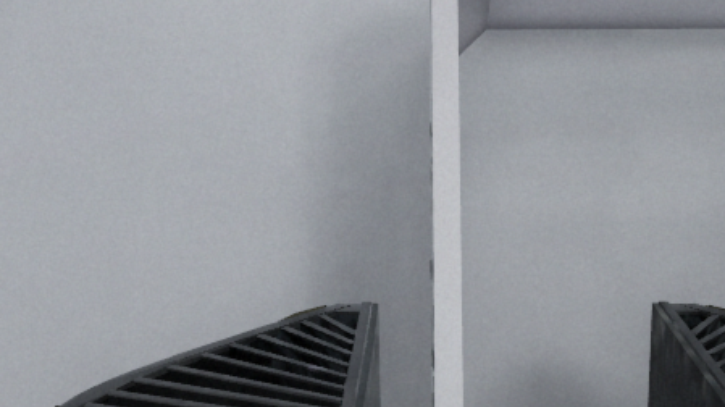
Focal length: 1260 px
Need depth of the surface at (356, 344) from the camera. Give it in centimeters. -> It's about 11.8 cm away.
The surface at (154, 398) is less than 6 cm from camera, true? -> no
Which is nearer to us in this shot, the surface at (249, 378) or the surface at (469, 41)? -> Looks like the surface at (249, 378).
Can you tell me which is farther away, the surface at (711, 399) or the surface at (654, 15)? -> the surface at (654, 15)
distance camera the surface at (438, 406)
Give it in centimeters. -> 11.7 cm from the camera.
